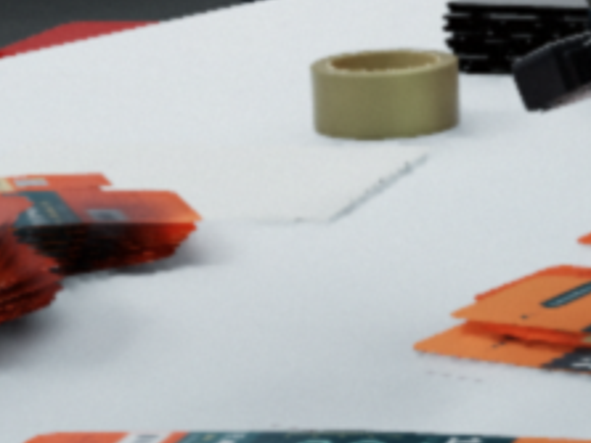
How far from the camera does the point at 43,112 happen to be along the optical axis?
215.7 centimetres

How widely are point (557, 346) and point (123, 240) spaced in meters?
0.319

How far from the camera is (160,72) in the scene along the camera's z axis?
229.7 centimetres

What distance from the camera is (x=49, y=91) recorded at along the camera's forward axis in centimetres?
224.3

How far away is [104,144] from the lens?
2.015 m

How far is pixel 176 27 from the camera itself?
8.256 feet

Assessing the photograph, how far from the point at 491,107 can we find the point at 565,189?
288 mm

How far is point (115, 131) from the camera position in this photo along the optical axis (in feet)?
6.790

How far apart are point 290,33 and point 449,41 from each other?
0.899 feet

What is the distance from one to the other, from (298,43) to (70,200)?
716 mm

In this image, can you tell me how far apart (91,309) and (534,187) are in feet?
1.174

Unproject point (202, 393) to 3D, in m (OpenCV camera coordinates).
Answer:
(-0.045, 0.084, 1.401)

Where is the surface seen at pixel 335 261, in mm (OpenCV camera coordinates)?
(23, 23, 1649)

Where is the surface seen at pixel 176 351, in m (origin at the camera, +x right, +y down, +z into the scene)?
(-0.061, 0.066, 1.479)

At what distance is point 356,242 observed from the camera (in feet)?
5.547

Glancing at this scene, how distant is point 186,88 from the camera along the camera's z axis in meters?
2.221

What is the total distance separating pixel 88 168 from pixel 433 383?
0.591m

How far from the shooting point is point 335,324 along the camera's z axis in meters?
1.512
